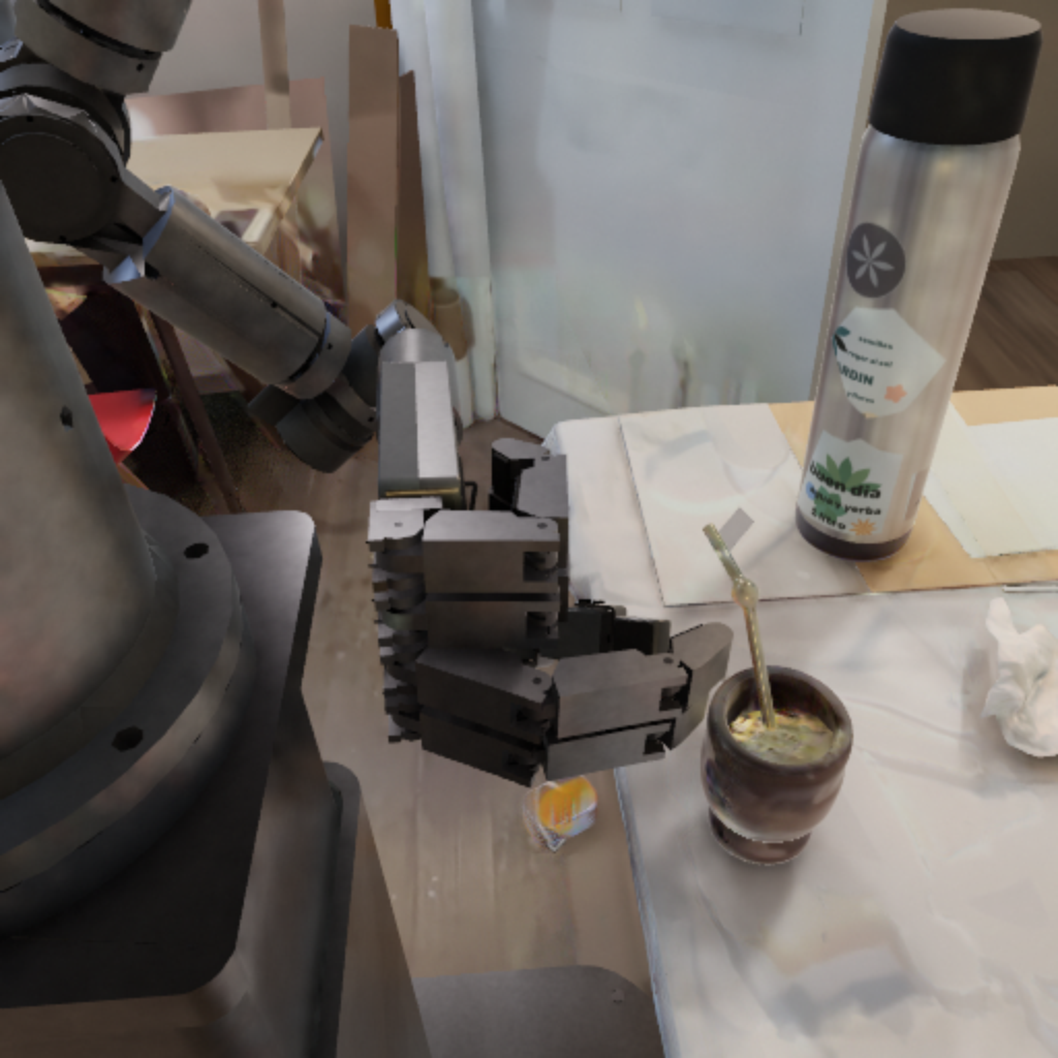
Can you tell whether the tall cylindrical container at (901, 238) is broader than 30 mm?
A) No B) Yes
B)
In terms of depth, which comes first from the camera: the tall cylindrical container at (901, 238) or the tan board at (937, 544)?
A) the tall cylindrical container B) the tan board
A)
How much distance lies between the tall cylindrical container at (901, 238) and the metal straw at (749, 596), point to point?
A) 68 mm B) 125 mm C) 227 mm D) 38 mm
C)
